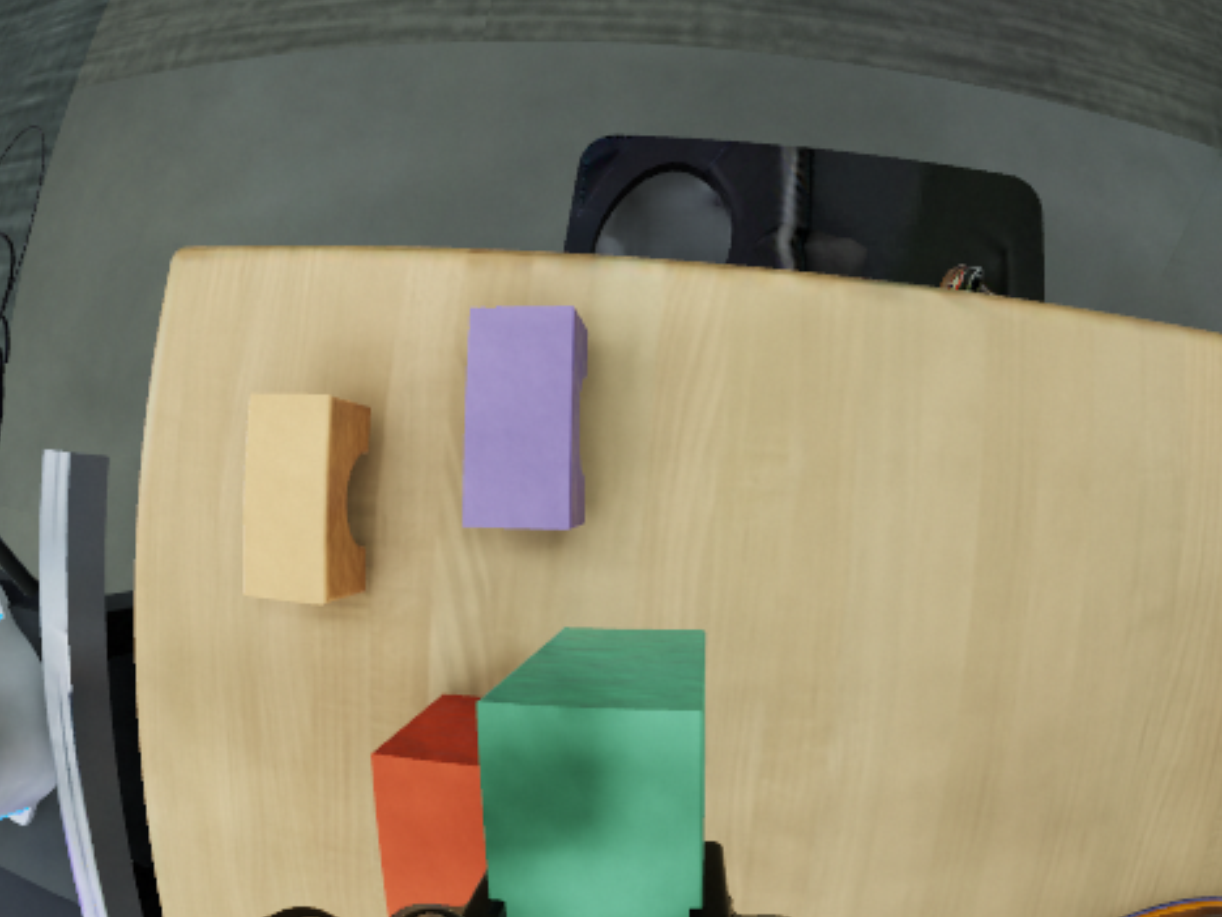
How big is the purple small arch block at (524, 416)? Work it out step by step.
Physical size ≈ 7.4 cm
Opposite edges: (523, 527), (526, 305)
Size in the image = √((526 - 523)² + (527 - 305)²) = 222 px
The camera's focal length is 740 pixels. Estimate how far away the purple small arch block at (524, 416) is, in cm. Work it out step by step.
Distance = focal length · physical size / size in the image = 740 · 7.4 / 222 = 24.7 cm
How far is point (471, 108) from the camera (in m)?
1.332
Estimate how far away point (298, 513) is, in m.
0.237
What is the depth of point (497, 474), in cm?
24.0
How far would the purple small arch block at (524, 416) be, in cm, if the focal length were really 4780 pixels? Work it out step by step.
Distance = focal length · physical size / size in the image = 4780 · 7.4 / 222 = 159.3 cm
